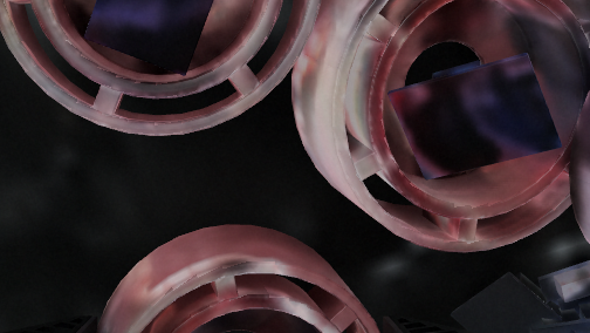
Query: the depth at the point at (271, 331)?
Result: approx. 17.5 cm
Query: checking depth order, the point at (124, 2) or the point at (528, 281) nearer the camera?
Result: the point at (124, 2)
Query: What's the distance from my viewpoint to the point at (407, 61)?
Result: approx. 16.2 cm
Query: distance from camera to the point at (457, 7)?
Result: approx. 16.2 cm
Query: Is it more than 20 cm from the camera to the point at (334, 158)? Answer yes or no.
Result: no
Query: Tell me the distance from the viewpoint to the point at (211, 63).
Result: approx. 15.4 cm
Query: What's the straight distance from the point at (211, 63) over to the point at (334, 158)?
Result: approx. 2.8 cm
